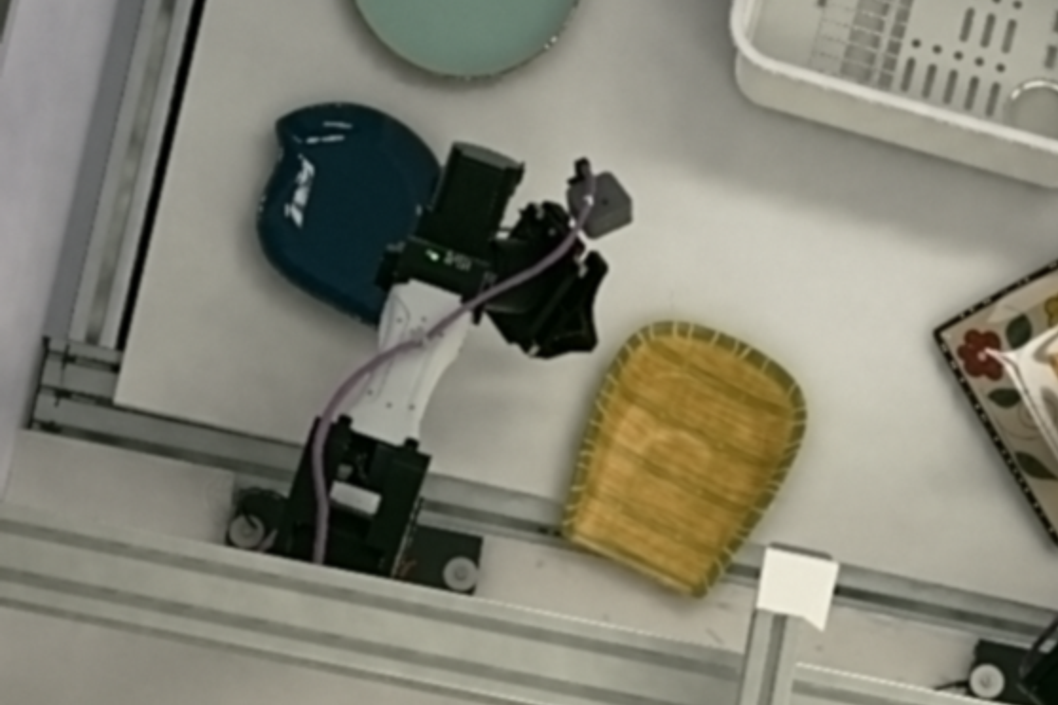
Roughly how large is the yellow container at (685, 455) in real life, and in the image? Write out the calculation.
Physical size ~ 20.9 cm
Edge pixels: (631, 566), (736, 339)
Size in the image = sqrt((736 - 631)**2 + (566 - 339)**2) = 250 px
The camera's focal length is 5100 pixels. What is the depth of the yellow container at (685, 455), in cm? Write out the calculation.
Distance = focal length * physical size / size in the image = 5100 * 20.9 / 250 = 426.4 cm
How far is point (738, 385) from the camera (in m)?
4.199
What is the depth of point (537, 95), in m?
4.255
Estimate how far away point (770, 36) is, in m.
4.271
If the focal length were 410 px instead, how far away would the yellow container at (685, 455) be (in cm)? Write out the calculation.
Distance = focal length * physical size / size in the image = 410 * 20.9 / 250 = 34.3 cm
